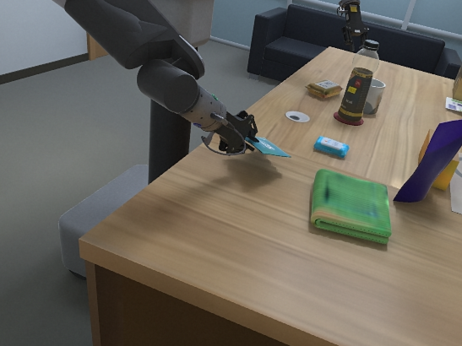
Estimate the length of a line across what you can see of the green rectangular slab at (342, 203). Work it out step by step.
Physical size ~ 14.4 cm
Edges: (312, 196), (389, 215)
Size in the image = sqrt((389 - 312)**2 + (215 - 196)**2) = 79 px
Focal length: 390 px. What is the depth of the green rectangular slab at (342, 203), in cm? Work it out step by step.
Depth = focal length * physical size / size in the image = 390 * 14.4 / 79 = 71.1 cm
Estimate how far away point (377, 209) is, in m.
0.726
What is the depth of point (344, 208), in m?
0.706
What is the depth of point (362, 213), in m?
0.707
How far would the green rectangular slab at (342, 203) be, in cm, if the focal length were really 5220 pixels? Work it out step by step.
Depth = focal length * physical size / size in the image = 5220 * 14.4 / 79 = 951.5 cm
